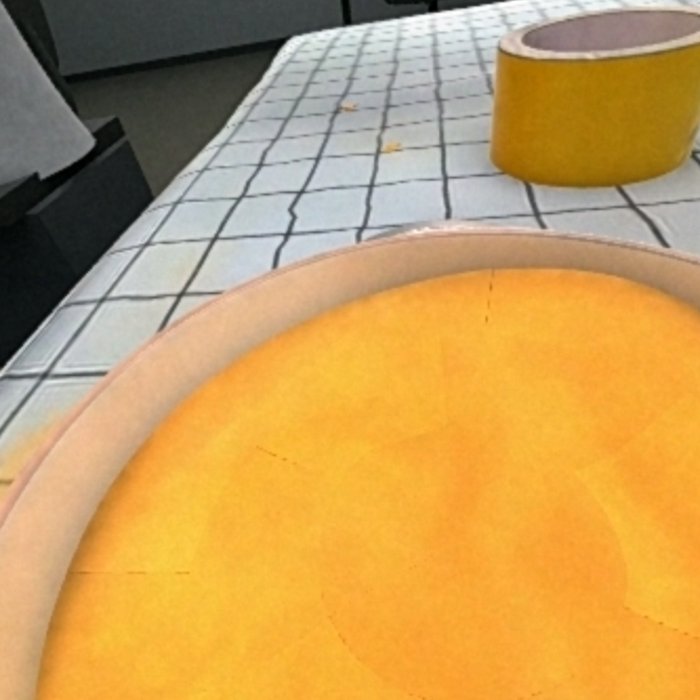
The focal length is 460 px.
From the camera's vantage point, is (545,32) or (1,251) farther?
(1,251)

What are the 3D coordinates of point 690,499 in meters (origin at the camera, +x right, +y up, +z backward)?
(0.043, -0.019, -0.057)

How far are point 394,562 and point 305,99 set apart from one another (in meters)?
0.43

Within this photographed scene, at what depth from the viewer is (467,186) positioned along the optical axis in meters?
0.24

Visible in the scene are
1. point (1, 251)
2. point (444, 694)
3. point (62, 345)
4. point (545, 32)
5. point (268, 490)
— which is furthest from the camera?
point (1, 251)

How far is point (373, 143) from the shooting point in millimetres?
310

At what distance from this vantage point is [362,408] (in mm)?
82

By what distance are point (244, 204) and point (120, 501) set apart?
0.727 feet

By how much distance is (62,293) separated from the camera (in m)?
0.36

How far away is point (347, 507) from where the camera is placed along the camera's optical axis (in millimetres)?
65

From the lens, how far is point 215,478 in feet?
0.24

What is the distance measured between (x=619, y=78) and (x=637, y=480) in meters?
0.19

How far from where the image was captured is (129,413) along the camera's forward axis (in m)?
0.08

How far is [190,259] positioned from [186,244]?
0.64 inches

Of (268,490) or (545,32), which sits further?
(545,32)

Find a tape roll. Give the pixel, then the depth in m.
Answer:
(587,91), 0.203 m

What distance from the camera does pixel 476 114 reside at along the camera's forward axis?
0.33 metres

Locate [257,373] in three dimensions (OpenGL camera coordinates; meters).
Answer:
(-0.019, -0.005, -0.090)
